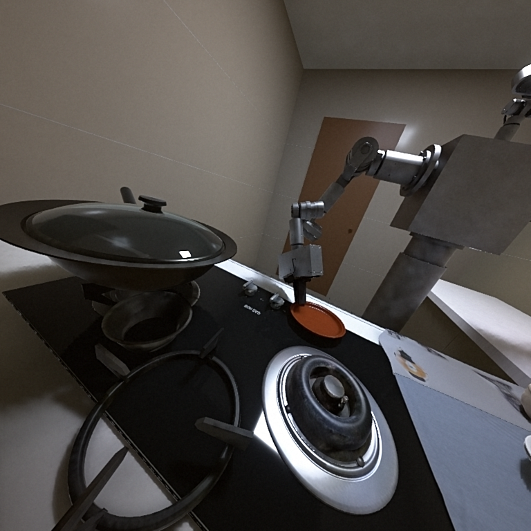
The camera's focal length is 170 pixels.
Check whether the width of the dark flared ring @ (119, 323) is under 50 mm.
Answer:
no
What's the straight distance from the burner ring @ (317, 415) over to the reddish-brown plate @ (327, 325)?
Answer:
242 mm
